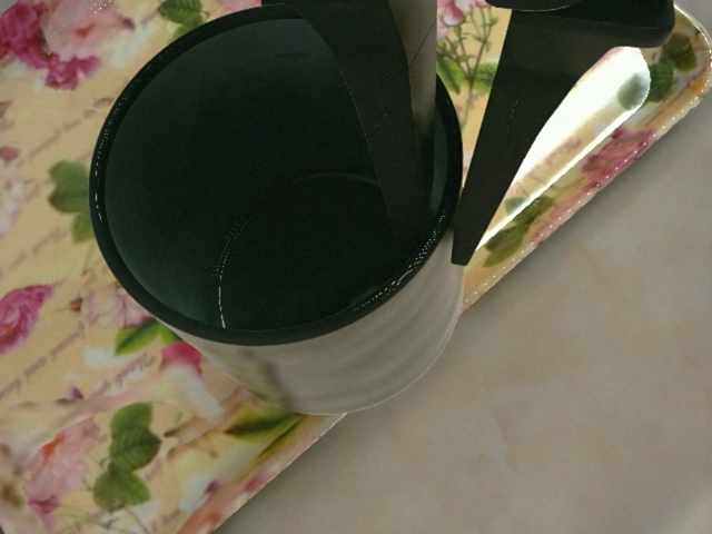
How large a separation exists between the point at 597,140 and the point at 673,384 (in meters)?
0.092

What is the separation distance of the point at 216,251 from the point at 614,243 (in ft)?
0.460

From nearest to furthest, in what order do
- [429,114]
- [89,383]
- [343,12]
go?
[343,12] < [429,114] < [89,383]

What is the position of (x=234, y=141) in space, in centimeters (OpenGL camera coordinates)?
(-3.6, 3.7, -30.2)

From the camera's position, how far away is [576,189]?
1.165ft

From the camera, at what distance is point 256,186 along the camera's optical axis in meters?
0.328

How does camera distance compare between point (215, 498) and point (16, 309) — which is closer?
point (215, 498)

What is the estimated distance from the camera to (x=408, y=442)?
0.344 meters

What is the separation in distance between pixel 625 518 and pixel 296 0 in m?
0.212

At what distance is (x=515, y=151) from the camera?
21.5cm

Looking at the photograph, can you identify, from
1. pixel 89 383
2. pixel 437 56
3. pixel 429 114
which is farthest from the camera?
pixel 437 56

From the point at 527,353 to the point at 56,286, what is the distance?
172 millimetres

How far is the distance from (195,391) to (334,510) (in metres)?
0.064

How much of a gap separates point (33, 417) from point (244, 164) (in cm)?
12.4

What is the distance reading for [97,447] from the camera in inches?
13.85

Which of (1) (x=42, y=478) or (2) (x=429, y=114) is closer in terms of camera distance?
(2) (x=429, y=114)

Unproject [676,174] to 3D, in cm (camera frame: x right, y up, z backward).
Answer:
(11.5, 3.3, -36.6)

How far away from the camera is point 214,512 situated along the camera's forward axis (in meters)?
0.328

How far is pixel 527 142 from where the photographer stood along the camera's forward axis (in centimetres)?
21.3

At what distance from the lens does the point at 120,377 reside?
360mm

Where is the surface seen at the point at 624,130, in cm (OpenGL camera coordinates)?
(9.7, 4.9, -37.0)

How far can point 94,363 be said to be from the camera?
36.3 cm

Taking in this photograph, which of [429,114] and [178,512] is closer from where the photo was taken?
[429,114]
